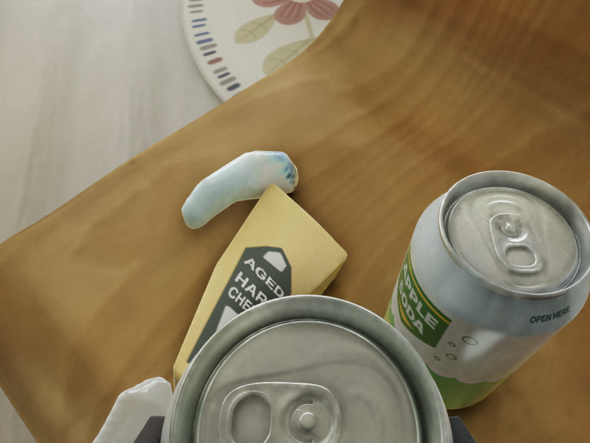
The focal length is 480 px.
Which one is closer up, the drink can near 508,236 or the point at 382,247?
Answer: The drink can near 508,236
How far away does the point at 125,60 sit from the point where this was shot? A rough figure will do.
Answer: Roughly 124 cm
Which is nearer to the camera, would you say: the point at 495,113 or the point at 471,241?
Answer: The point at 471,241
